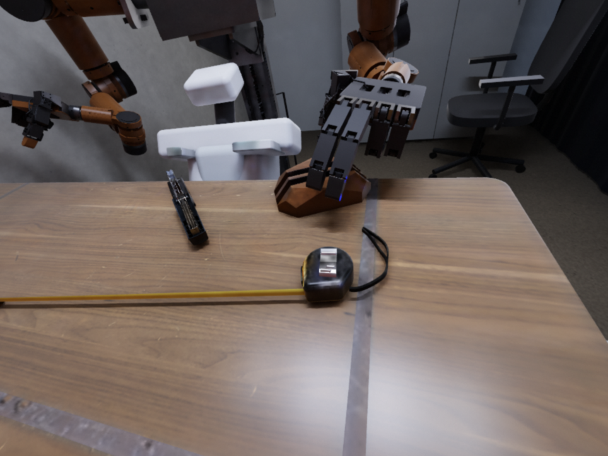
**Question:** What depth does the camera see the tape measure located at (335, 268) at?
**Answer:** That's 30.4 centimeters.

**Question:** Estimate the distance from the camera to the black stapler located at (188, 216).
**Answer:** 46.0 centimeters, roughly.

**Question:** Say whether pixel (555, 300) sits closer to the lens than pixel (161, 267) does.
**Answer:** Yes.

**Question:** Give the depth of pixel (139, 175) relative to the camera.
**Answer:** 139.8 centimeters or so.

